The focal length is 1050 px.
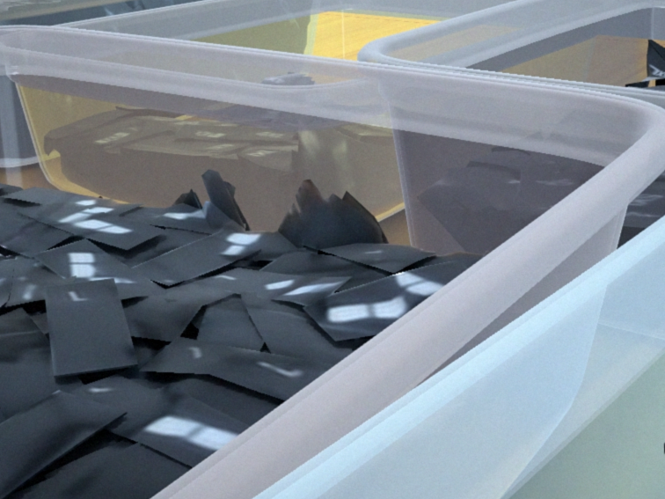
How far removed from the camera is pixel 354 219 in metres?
0.189

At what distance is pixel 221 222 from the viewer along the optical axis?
0.204 m

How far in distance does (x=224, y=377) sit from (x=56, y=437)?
0.078ft

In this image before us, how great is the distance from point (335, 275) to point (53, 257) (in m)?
0.051

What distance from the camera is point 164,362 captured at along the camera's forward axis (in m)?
0.144

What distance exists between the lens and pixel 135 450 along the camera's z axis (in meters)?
0.124

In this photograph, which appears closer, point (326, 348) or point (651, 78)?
point (326, 348)

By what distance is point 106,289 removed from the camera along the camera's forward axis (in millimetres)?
165

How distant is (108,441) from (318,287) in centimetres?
5.0

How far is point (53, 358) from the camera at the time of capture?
0.143 m

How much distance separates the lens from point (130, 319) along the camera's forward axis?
158 millimetres

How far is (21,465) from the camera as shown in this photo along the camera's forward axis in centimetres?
11.8

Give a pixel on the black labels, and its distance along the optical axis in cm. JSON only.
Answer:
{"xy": [67, 240], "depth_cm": 20.2}

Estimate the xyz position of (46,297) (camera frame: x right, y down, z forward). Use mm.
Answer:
(-44, 7, 162)

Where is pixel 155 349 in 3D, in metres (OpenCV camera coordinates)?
(-0.026, 0.015, 0.153)

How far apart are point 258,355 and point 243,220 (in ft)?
0.210

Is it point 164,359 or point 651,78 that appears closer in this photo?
point 164,359

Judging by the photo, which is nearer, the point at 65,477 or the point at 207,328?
the point at 65,477
